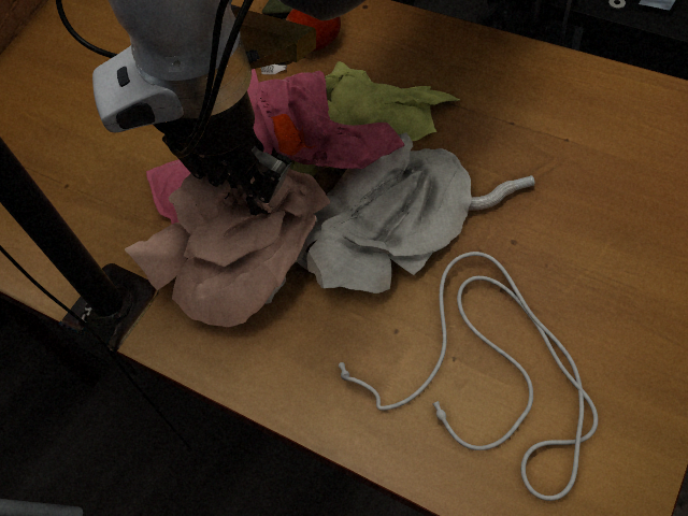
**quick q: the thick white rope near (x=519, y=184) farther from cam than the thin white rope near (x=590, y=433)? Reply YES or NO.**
YES.

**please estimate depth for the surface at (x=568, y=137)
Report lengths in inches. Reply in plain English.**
The depth is 33.9 in.

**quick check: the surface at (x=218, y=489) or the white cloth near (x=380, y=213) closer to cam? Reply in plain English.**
I'd say the white cloth near (x=380, y=213).

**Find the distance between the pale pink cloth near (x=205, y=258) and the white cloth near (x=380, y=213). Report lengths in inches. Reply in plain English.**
roughly 7.4 in

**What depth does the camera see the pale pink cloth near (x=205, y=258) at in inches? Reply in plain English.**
Maybe 29.4 in.

